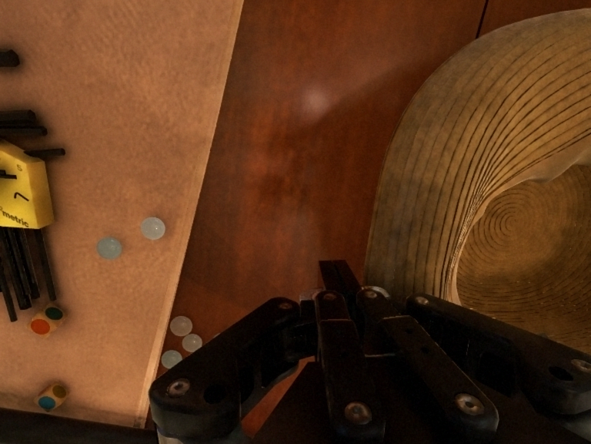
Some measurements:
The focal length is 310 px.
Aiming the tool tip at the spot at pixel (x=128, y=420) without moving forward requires 17.7 cm to the left and 19.8 cm down.
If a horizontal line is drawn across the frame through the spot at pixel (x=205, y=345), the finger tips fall above it.
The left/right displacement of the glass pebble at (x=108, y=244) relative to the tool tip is 16.1 cm to the left.
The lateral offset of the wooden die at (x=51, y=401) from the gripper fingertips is 23.1 cm to the left.
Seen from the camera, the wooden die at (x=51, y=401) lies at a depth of 27.8 cm.
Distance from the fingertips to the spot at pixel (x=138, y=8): 21.9 cm.
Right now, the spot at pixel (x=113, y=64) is 21.0 cm from the gripper tips.
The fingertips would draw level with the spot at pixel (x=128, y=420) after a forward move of 9.8 cm.
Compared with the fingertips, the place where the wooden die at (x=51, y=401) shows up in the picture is lower.
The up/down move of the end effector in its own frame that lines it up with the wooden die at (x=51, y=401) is 15.4 cm down.
